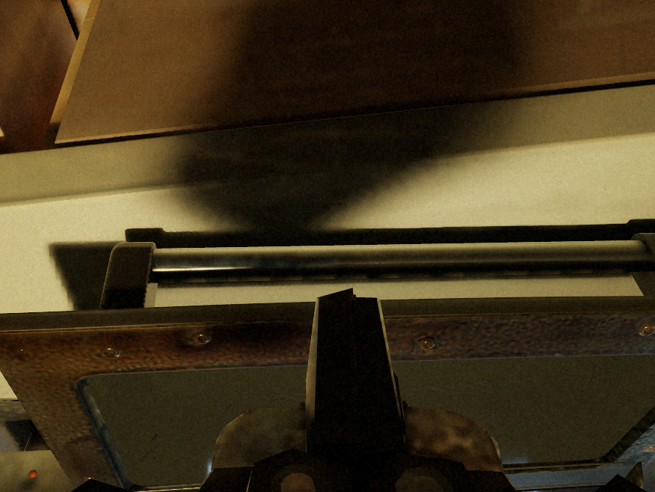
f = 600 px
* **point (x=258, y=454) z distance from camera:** 2.9 inches
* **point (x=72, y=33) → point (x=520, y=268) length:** 14.0 inches
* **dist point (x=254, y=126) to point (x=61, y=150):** 3.7 inches
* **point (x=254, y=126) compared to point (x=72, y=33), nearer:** Point (x=254, y=126)
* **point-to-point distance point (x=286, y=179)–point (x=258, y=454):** 8.0 inches
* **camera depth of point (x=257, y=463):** 2.5 inches
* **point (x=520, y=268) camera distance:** 11.2 inches
